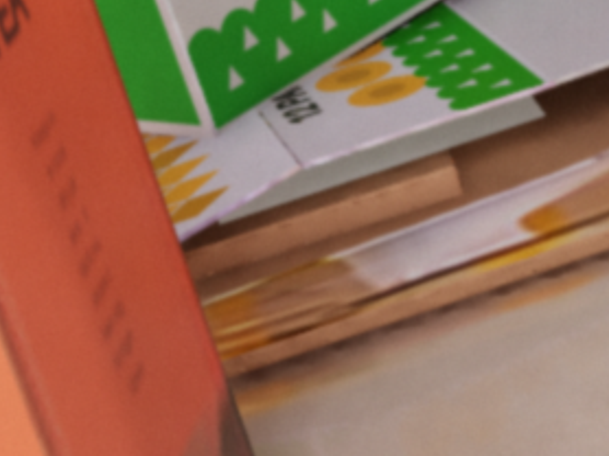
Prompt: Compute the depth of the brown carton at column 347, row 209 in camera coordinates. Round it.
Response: Approximately 107cm

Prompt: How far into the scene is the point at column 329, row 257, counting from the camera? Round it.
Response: Approximately 105cm

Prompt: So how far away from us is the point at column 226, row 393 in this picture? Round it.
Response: Approximately 86cm

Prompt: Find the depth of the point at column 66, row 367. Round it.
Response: Approximately 73cm

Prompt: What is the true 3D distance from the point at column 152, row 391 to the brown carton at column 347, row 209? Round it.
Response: Approximately 29cm

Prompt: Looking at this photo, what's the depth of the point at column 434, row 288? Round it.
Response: Approximately 100cm

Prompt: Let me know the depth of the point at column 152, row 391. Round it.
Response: Approximately 79cm

